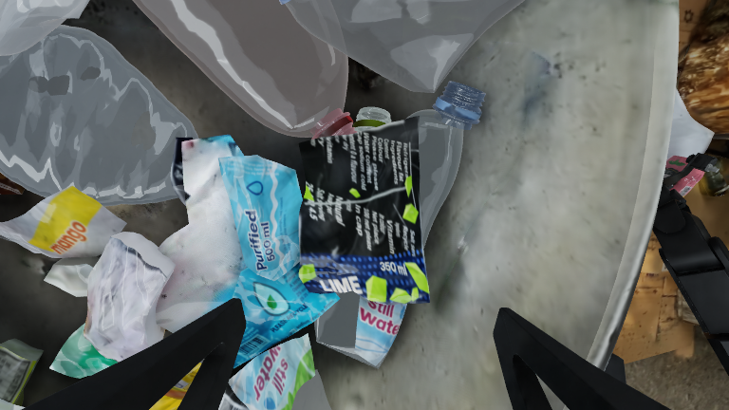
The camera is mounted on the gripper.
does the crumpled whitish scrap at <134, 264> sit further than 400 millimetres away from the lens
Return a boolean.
False
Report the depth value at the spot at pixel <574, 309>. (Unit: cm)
13.8
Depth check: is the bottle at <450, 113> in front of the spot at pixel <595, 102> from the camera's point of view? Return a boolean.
False
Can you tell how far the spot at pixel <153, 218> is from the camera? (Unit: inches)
8.6
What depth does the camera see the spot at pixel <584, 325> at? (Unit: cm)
13.3
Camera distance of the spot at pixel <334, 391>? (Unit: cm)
20.6
